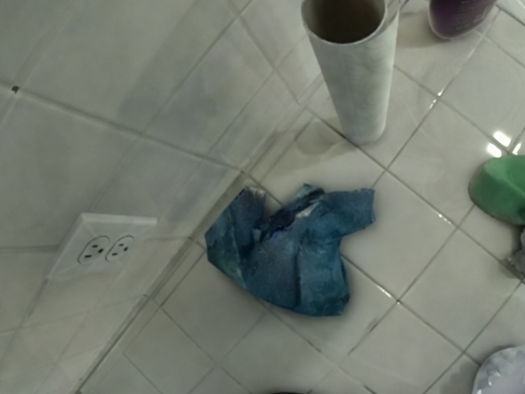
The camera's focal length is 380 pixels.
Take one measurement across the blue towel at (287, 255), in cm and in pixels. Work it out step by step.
True size ≈ 13.1 cm
Opposite edges: (283, 308), (292, 198)
Size in the image = sqrt((292 - 283)^2 + (308 - 198)^2) = 110 px
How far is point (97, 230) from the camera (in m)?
0.276
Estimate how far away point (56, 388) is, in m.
0.416
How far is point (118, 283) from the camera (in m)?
0.386
